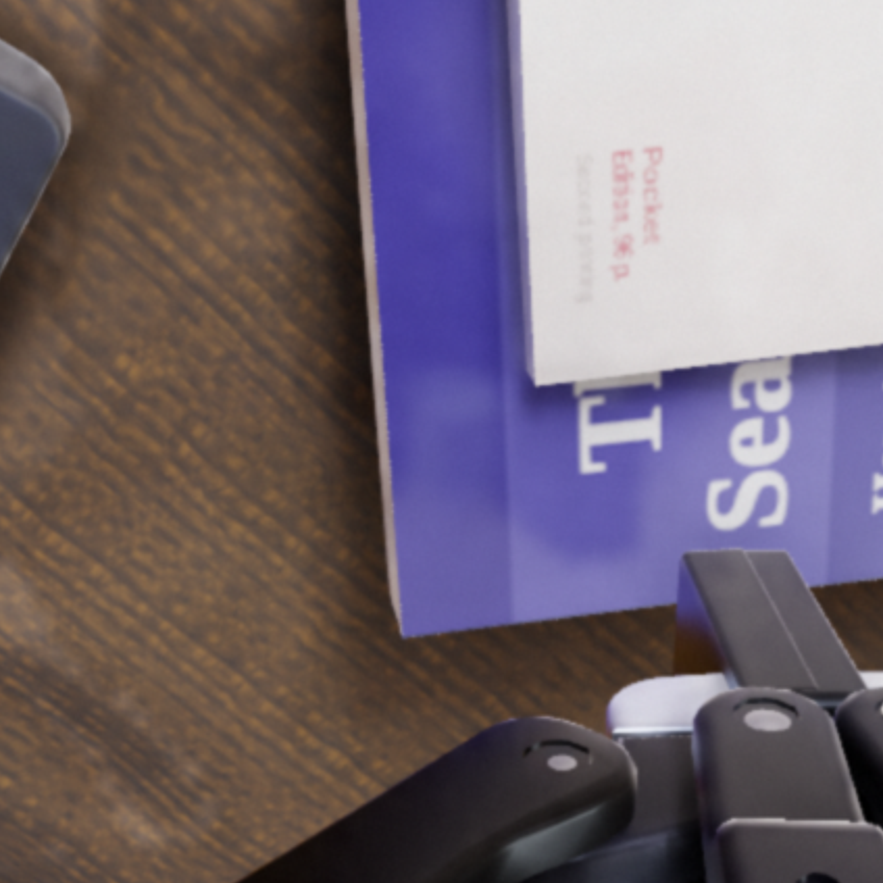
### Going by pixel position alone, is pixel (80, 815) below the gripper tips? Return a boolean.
true

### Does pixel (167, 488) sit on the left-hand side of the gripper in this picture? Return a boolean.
true

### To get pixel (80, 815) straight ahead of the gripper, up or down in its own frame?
down

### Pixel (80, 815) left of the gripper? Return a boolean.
true

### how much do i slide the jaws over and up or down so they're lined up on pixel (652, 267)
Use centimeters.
left 0.7 centimeters; up 3.8 centimeters

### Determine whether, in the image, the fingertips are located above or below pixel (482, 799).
above

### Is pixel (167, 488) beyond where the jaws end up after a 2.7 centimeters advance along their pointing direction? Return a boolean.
true

